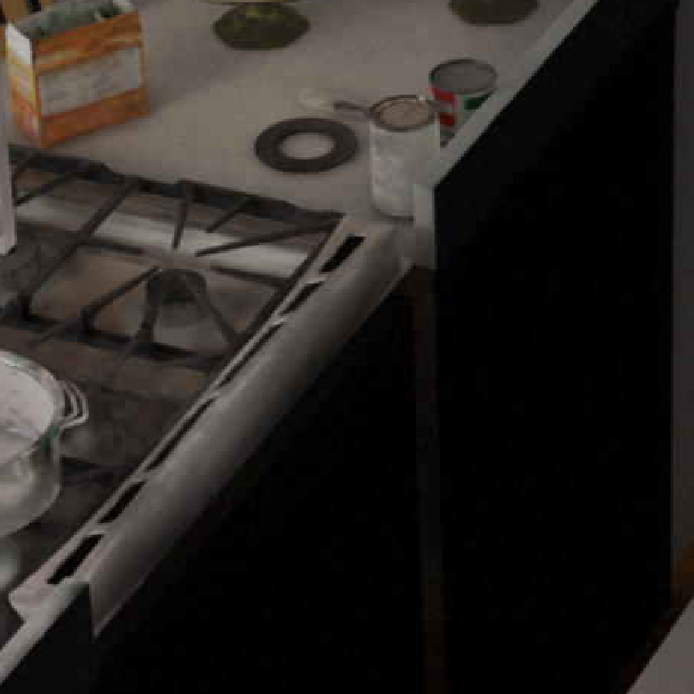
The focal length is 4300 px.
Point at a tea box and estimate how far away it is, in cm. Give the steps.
Pixel: (64, 103)
Edges: (10, 87), (143, 45)
Span in pixels = √((143 − 10)² + (87 − 45)²) = 139 px
Physical span ≈ 15.6 cm
Distance = focal length × physical span ÷ span in pixels = 4300 × 15.6 ÷ 139 = 482.6 cm
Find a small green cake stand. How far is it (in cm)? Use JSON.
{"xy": [472, 5], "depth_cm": 497.8}
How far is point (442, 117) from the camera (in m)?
4.64
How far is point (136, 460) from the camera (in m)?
4.22
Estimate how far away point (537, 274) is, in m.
4.82
